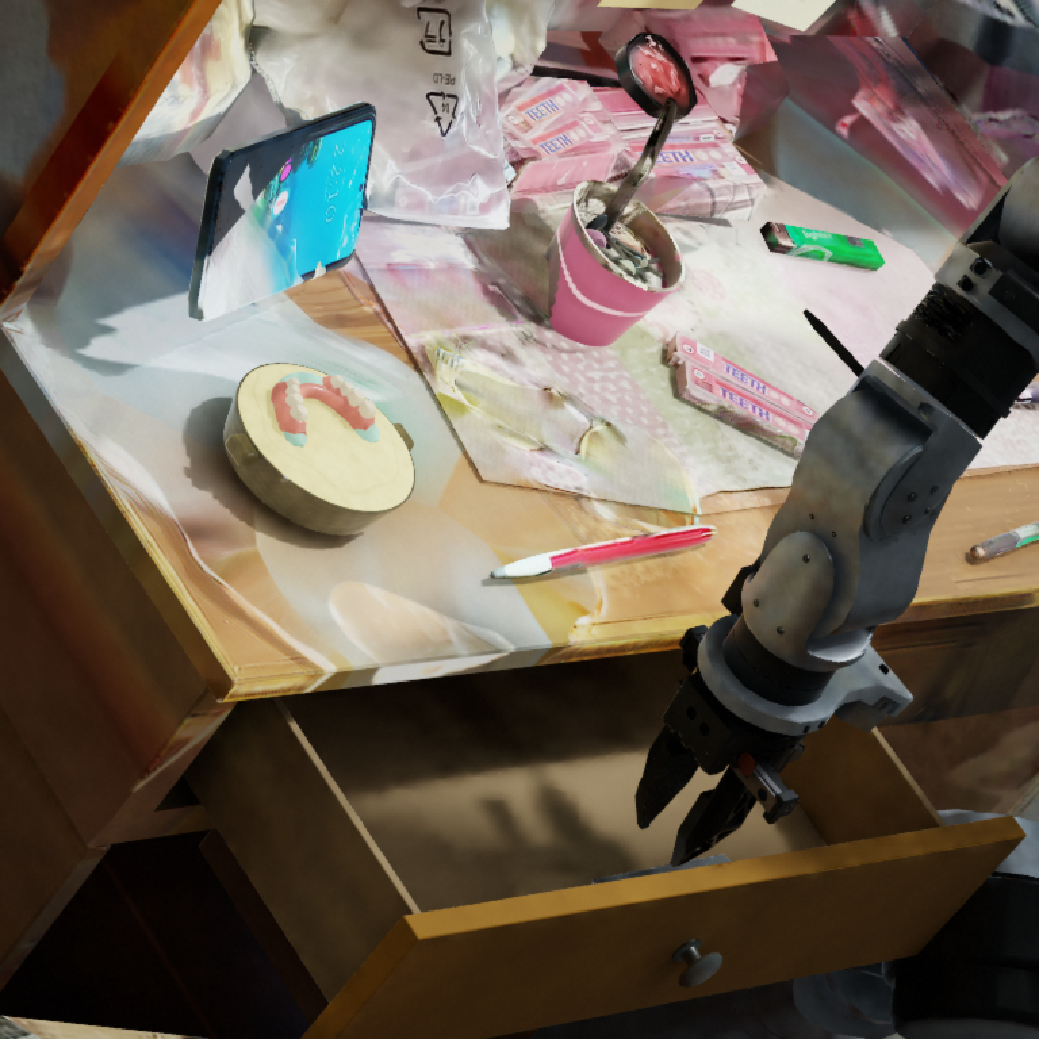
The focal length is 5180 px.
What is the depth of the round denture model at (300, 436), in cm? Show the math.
Real size ≈ 8.8 cm
Edge pixels: (238, 385), (392, 512)
Apparent size = √((392 − 238)² + (512 − 385)²) = 200 px
Distance = focal length × real size / apparent size = 5180 × 8.8 / 200 = 227.9 cm
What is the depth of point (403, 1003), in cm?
218.6
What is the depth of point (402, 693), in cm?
238.7
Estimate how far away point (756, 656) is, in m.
2.270
